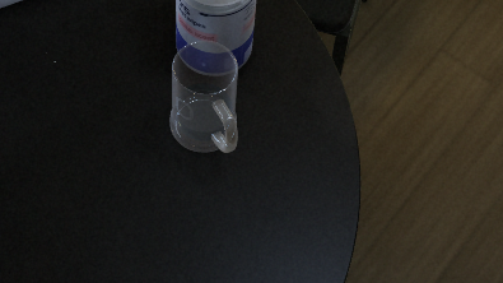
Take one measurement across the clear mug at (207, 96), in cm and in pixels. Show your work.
True span: about 8.4 cm
Edge pixels: (171, 96), (235, 96)
Apparent span = 235 - 171 = 64 px
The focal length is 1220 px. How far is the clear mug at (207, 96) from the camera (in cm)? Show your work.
Distance = focal length * true span / apparent span = 1220 * 8.4 / 64 = 160.1 cm
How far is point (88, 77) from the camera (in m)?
1.730
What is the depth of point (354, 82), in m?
2.679
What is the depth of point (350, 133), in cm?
174.7
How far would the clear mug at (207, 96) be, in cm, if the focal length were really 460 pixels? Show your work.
Distance = focal length * true span / apparent span = 460 * 8.4 / 64 = 60.4 cm
